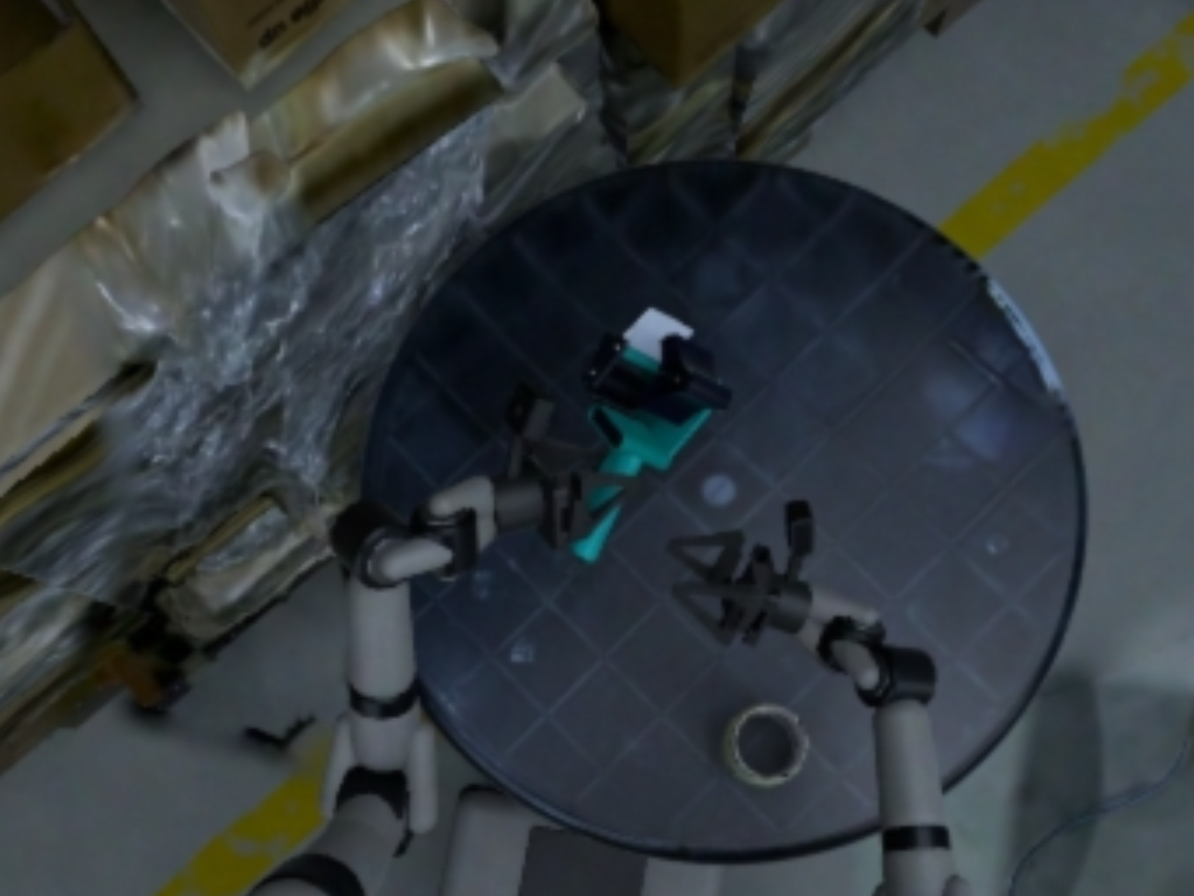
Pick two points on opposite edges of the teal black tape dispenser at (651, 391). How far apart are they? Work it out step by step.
Real span ≈ 13.0 cm
Endpoints: (592, 424), (714, 358)
Span in pixels = √((714 - 592)² + (424 - 358)²) = 139 px
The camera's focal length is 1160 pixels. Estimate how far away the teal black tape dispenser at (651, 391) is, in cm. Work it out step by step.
Distance = focal length × real span / span in pixels = 1160 × 13.0 / 139 = 108.5 cm
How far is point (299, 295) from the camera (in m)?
1.35
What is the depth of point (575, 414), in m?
1.51
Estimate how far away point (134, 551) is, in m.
1.58
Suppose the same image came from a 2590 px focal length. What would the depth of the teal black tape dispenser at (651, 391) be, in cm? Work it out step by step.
Distance = focal length × real span / span in pixels = 2590 × 13.0 / 139 = 242.2 cm
